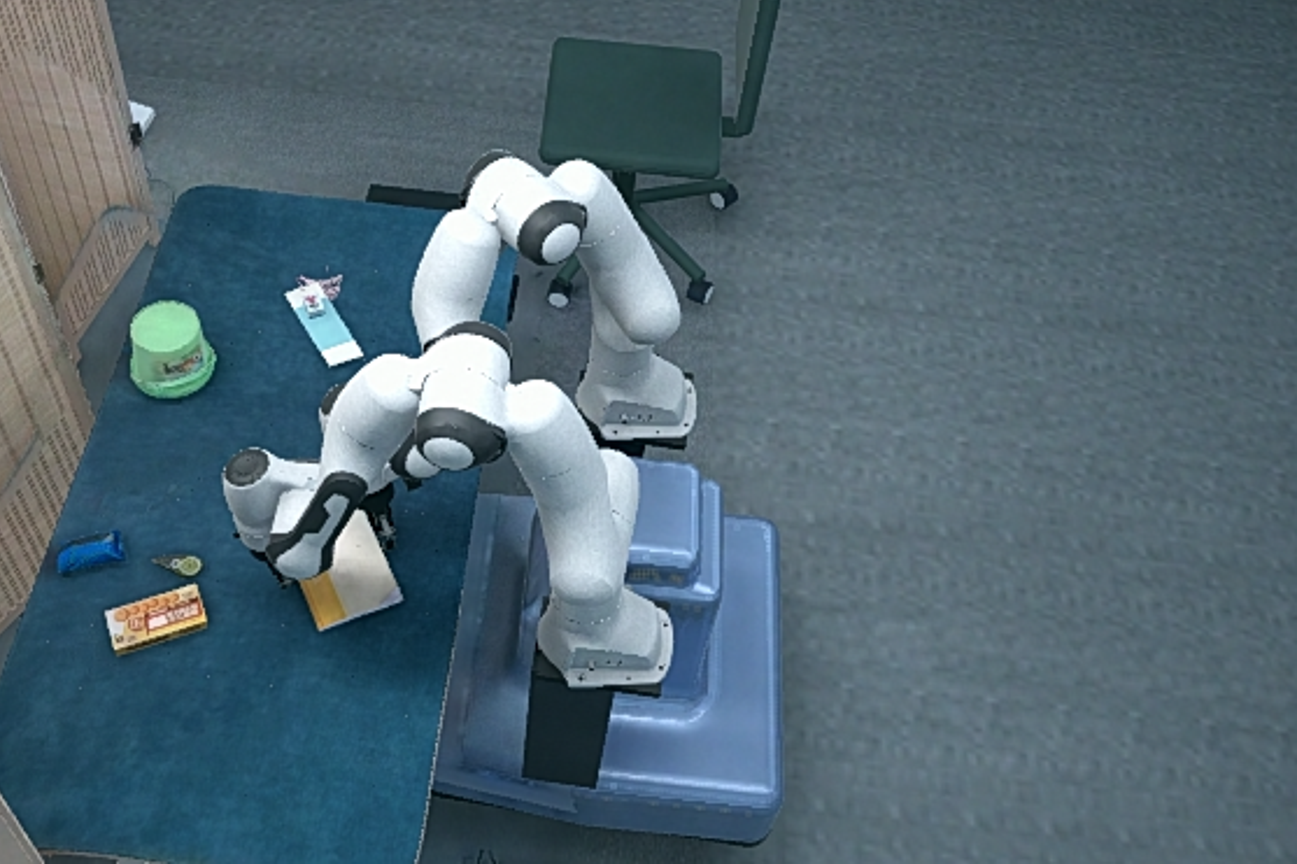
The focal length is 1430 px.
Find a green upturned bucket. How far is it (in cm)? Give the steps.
Position in the image: (159, 366)
Endpoints: (173, 300), (173, 397)
Span in pixels = 397 - 300 = 97 px
Actual span ≈ 17.7 cm
Distance from the camera = focal length · actual span / span in pixels = 1430 · 17.7 / 97 = 260.9 cm
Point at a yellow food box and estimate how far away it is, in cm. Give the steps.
Position in the image: (138, 622)
Endpoints: (109, 634), (202, 605)
Span in pixels = √((202 - 109)² + (634 - 605)²) = 97 px
Actual span ≈ 15.0 cm
Distance from the camera = focal length · actual span / span in pixels = 1430 · 15.0 / 97 = 221.1 cm
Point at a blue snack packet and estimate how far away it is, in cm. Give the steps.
Position in the image: (108, 550)
Endpoints: (58, 556), (120, 544)
Span in pixels = √((120 - 58)² + (556 - 544)²) = 63 px
Actual span ≈ 10.1 cm
Distance from the camera = focal length · actual span / span in pixels = 1430 · 10.1 / 63 = 229.3 cm
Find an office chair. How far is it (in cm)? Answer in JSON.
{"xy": [662, 124], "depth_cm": 356.0}
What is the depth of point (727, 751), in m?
2.73
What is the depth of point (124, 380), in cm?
264.6
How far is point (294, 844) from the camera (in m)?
2.13
